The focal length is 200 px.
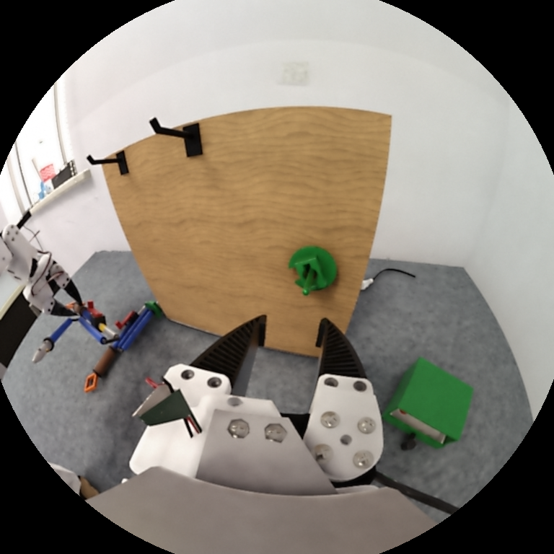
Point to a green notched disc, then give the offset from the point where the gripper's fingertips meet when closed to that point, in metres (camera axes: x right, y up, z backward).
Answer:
(327,261), offset (0.025, 0.039, -0.021)

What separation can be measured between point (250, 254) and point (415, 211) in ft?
1.152

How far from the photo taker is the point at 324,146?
97 millimetres

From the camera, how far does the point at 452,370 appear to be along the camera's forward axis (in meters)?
0.196

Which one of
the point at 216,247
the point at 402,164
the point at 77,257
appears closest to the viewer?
the point at 216,247

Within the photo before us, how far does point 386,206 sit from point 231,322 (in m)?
0.333

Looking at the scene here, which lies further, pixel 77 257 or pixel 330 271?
pixel 77 257

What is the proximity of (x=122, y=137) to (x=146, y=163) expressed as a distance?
0.344 meters

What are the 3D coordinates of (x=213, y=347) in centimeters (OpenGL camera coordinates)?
(-2.7, -3.0, -8.1)

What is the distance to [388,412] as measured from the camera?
161mm

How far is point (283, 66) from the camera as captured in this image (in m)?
0.194

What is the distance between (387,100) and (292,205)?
30.1cm

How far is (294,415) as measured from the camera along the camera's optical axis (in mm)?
50

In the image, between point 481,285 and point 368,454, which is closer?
point 368,454

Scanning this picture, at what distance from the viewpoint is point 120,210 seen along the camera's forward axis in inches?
6.69

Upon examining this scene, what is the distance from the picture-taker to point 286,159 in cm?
10.8

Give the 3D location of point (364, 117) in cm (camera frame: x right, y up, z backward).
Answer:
(4.7, 8.6, -7.9)

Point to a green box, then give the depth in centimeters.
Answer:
[426,401], 14.1 centimeters

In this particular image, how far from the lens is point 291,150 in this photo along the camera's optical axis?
0.103 meters
